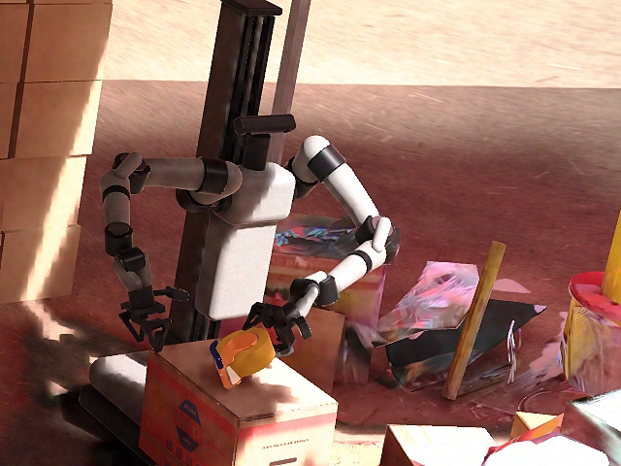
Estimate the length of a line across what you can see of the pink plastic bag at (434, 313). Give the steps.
Real span ≈ 18.4 cm
Opposite edges: (408, 292), (453, 329)
Apparent span = √((453 − 408)² + (329 − 292)²) = 58 px
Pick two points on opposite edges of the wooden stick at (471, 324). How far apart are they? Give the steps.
Real span ≈ 49.8 cm
Opposite edges: (447, 397), (499, 242)
Apparent span = √((499 − 447)² + (397 − 242)²) = 163 px
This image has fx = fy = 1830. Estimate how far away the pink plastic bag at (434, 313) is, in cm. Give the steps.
Depth = focal length × real span ÷ apparent span = 1830 × 18.4 ÷ 58 = 580.6 cm
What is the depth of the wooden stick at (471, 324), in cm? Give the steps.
Depth = focal length × real span ÷ apparent span = 1830 × 49.8 ÷ 163 = 559.1 cm
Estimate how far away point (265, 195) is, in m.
4.631
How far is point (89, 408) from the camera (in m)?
4.912
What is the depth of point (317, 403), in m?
4.255
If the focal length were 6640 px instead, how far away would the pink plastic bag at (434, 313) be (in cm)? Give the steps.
Depth = focal length × real span ÷ apparent span = 6640 × 18.4 ÷ 58 = 2106.5 cm
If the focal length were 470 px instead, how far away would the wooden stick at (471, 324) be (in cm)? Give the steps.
Depth = focal length × real span ÷ apparent span = 470 × 49.8 ÷ 163 = 143.6 cm
